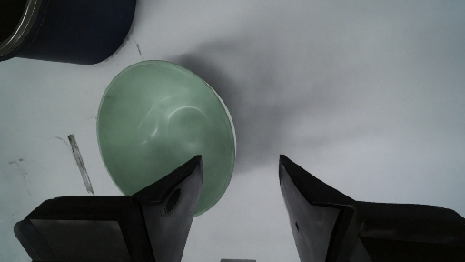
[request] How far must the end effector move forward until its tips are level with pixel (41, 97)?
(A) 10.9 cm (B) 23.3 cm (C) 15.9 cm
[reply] (C)
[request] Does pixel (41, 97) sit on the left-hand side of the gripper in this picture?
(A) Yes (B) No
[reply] (A)
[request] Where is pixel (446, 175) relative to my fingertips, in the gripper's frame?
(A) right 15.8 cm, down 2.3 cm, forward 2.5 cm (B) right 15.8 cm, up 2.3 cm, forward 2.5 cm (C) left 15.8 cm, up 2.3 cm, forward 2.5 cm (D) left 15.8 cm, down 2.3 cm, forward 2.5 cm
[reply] (A)
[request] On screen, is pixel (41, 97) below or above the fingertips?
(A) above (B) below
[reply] (A)
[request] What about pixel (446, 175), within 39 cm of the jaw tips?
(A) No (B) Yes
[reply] (B)
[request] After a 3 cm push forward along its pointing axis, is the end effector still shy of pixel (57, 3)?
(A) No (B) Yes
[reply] (B)
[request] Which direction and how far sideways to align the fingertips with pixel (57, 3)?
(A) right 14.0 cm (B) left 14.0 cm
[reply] (B)
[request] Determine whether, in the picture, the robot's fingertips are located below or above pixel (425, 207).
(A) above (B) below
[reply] (A)
